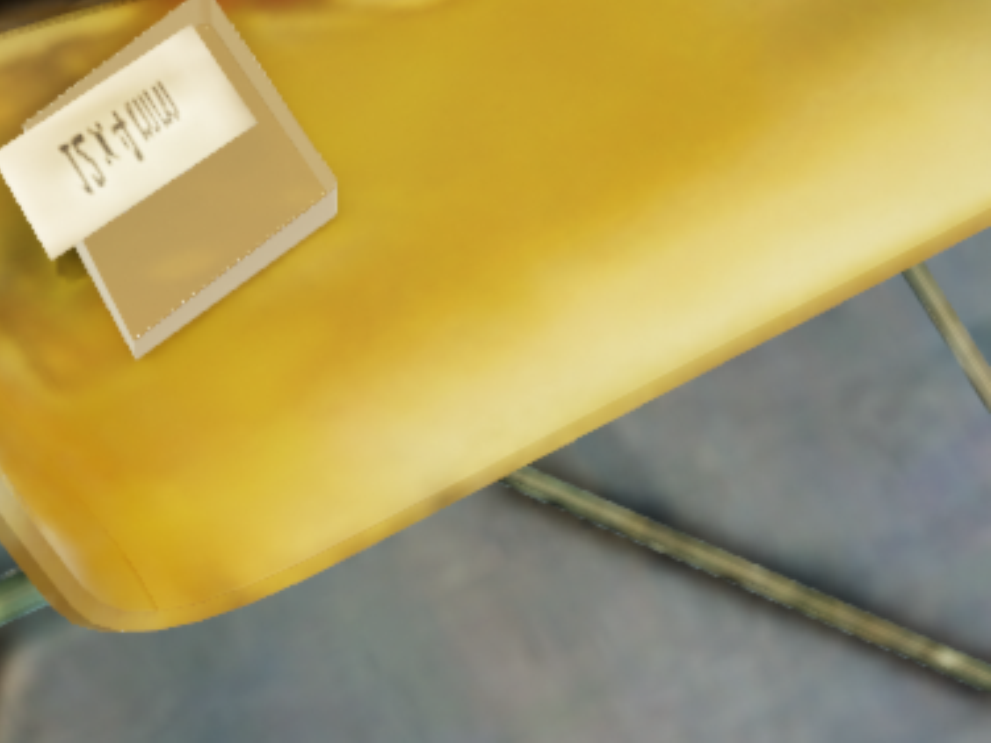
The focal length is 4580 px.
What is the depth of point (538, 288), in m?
1.243
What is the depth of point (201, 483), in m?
1.211
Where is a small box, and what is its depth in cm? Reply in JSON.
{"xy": [159, 140], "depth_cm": 125.3}
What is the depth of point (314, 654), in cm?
197.0
